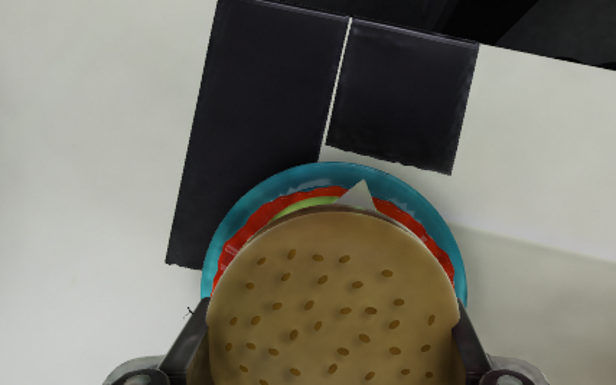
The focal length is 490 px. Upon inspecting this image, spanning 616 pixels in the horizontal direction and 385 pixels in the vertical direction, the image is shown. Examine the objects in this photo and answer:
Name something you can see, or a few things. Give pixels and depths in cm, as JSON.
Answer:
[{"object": "toy burger", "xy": [359, 299], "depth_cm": 11.3}]

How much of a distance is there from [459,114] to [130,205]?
13.2cm

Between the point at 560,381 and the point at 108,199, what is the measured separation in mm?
191

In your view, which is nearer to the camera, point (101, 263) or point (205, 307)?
point (205, 307)

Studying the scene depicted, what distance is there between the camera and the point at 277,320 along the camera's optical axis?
114mm

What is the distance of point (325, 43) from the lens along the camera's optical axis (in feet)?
0.617

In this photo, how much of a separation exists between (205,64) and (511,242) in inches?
5.36

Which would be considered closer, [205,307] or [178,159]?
[205,307]

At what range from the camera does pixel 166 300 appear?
195 millimetres

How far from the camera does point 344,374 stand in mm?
112

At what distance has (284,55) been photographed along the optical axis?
190mm

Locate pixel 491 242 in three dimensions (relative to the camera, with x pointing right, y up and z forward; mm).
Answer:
(71, -20, 183)

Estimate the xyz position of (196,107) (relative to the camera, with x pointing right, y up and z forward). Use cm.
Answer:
(-4.2, 3.2, 19.3)

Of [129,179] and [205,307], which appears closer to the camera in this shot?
[205,307]

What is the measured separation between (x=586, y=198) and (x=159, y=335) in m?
0.175

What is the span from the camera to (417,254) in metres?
0.119

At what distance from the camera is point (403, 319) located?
0.113 m

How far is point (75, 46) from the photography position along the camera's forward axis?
0.197 meters
